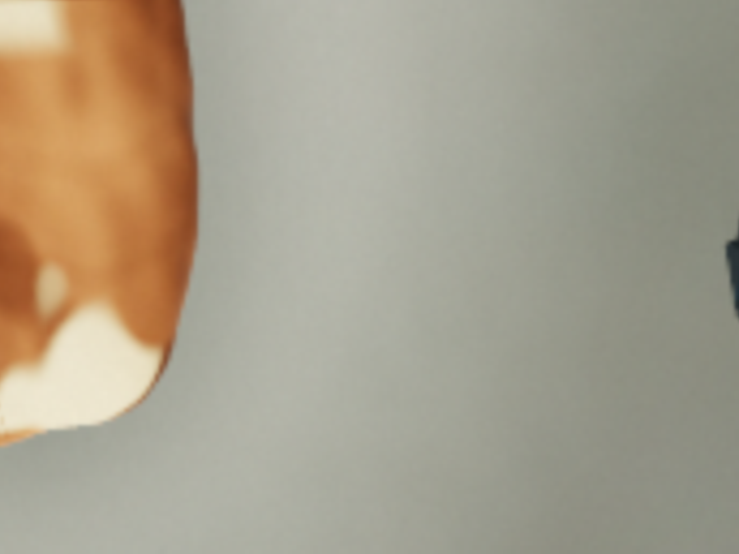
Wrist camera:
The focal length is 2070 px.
| the surface at (444, 401)–the surface at (693, 96) distance | 3 centimeters |
| the surface at (444, 401) camera distance | 16 centimeters |
| the surface at (204, 36) depth estimate | 16 centimeters |
| depth reading for the surface at (10, 45) | 13 centimeters |
| Distance (the surface at (616, 470), the surface at (19, 551)) | 5 centimeters |
